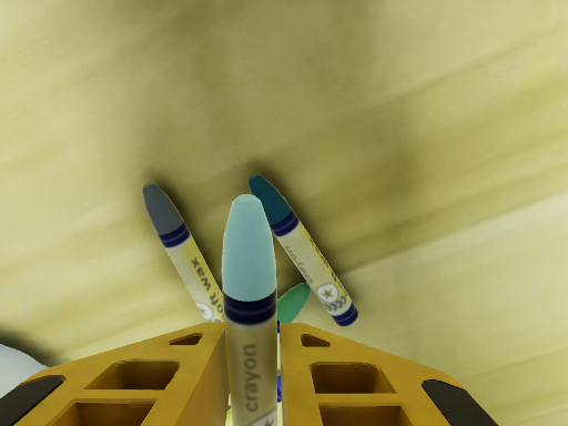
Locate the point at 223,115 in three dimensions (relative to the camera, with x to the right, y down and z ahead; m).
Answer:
(-0.019, -0.031, 0.137)

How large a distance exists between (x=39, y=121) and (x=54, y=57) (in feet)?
0.072

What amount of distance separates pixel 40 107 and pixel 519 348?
212 millimetres

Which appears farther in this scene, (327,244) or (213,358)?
(327,244)

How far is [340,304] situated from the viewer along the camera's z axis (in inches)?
6.41

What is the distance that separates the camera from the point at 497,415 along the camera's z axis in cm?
21.2

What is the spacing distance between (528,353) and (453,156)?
0.108 metres

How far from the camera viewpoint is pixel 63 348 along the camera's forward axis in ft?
0.607

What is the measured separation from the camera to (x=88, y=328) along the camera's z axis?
18.0cm

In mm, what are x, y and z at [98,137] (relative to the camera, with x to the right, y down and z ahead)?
(-61, -25, 140)

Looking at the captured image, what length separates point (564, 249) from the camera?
0.164 m

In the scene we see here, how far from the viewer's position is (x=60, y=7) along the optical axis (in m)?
0.121

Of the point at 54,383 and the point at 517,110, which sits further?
the point at 517,110

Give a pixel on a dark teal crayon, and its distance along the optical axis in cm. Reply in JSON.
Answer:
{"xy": [311, 271], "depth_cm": 15.5}

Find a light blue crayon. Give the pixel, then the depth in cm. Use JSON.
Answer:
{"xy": [251, 326], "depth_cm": 7.8}

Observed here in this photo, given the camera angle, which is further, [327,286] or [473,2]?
[327,286]

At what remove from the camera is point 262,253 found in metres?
0.073

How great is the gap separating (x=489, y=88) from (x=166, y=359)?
123mm

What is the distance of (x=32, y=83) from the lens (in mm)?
131
